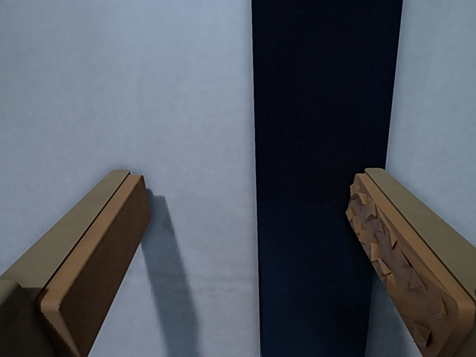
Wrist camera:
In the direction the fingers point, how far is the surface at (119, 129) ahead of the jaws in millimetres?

11 mm

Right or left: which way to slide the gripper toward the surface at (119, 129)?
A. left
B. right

A

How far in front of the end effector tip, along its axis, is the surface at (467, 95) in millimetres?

13 mm

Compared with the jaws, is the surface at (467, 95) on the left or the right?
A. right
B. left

A

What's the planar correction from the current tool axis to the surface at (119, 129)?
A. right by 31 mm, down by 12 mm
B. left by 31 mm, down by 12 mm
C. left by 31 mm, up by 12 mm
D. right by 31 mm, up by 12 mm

C

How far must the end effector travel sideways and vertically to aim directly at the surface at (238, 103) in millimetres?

left by 2 mm, up by 18 mm

